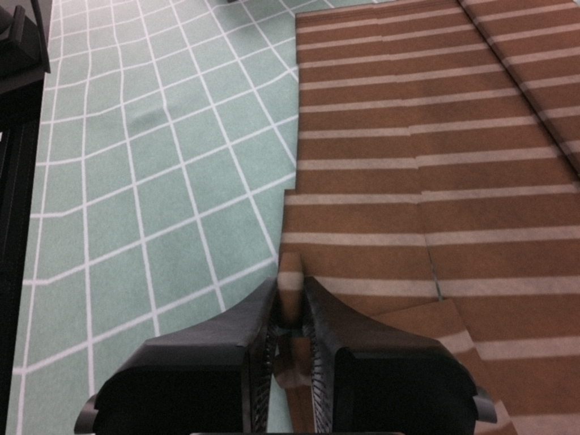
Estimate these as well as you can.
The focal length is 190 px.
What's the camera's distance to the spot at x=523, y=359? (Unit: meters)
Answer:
0.085 meters
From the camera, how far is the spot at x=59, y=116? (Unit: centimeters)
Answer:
18.2 centimeters
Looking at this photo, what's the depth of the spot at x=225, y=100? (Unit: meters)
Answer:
0.168 meters
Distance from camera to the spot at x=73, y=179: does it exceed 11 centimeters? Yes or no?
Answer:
yes
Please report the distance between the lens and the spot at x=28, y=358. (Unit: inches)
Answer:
4.3 inches
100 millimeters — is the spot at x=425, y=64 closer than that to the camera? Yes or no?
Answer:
no
